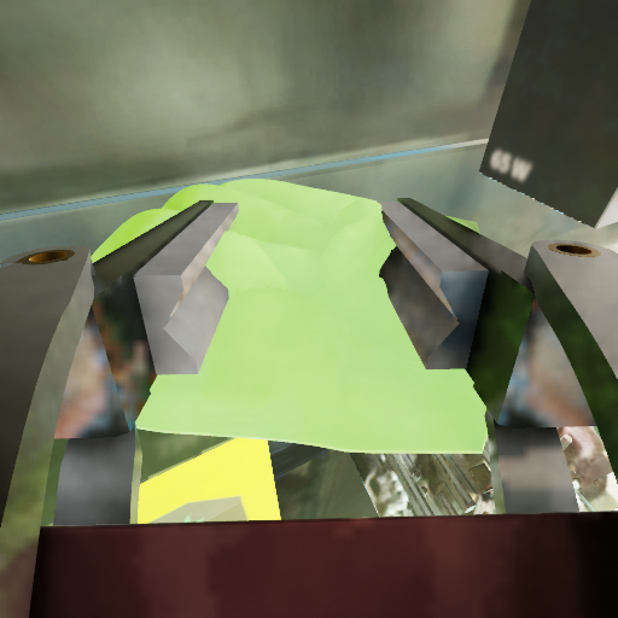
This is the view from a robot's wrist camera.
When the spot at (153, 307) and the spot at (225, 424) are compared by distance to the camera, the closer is the spot at (153, 307).
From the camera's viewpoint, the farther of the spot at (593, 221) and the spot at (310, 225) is the spot at (593, 221).
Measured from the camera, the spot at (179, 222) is 9 cm away.
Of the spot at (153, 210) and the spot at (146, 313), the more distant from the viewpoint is the spot at (153, 210).
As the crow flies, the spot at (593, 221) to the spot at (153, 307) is 20 cm.
